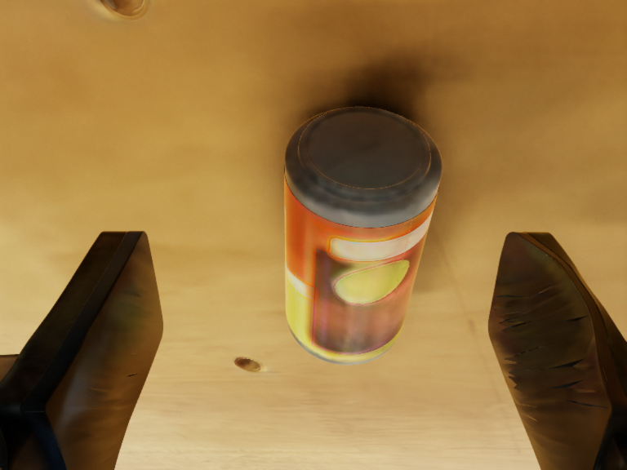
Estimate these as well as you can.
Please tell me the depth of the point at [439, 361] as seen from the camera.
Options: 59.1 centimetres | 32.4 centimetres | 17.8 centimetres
17.8 centimetres
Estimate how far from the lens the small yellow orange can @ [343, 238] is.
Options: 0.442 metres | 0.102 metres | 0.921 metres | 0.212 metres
0.102 metres
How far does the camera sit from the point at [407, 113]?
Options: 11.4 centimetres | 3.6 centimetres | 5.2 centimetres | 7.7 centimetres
11.4 centimetres
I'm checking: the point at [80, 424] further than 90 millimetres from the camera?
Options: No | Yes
No
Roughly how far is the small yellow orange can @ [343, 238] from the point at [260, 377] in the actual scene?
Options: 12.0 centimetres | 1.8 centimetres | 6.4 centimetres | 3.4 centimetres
12.0 centimetres
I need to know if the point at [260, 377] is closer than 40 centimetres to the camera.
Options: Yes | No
Yes
